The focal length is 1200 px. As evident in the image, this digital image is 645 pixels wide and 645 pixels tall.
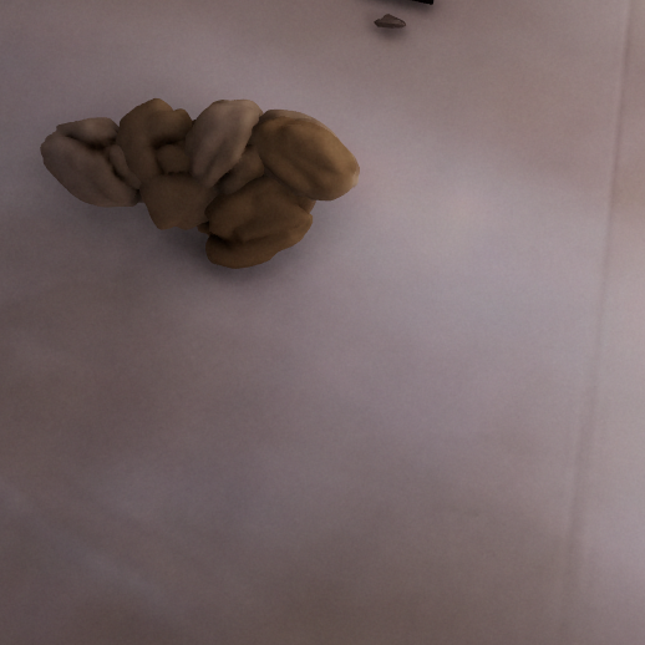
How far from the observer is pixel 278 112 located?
545 mm

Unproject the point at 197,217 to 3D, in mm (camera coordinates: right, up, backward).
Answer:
(-56, 48, -543)

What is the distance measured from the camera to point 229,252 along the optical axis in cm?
54.7

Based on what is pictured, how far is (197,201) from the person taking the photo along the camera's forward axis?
21.19 inches

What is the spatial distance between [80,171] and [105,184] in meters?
0.012

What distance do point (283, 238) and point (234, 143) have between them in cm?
4.8

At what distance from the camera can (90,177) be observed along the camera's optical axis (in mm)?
537

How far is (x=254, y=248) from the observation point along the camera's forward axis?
544 millimetres

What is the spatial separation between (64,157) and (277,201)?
9.5cm

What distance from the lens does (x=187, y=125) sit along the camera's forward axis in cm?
53.7

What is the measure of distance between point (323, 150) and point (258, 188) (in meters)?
0.034

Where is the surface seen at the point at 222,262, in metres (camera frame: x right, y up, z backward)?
(-0.045, 0.028, -0.549)

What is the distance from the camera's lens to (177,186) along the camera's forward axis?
21.08 inches

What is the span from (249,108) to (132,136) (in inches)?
2.07

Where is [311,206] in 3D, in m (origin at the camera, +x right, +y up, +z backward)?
(-0.005, 0.054, -0.555)

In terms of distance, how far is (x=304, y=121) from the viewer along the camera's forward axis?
540 millimetres

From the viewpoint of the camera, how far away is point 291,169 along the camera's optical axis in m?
0.533
